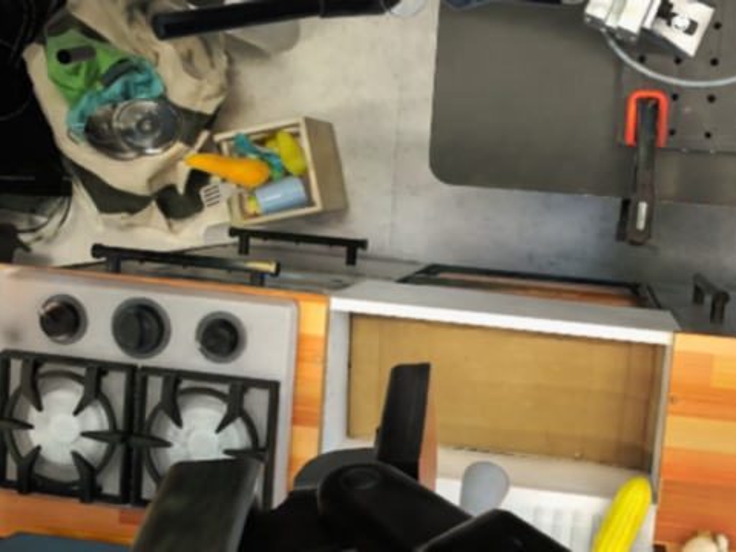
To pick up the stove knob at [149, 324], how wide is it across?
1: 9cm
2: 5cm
2: 5cm
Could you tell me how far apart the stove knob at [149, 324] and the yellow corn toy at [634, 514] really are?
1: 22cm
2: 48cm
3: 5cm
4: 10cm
2: 48cm
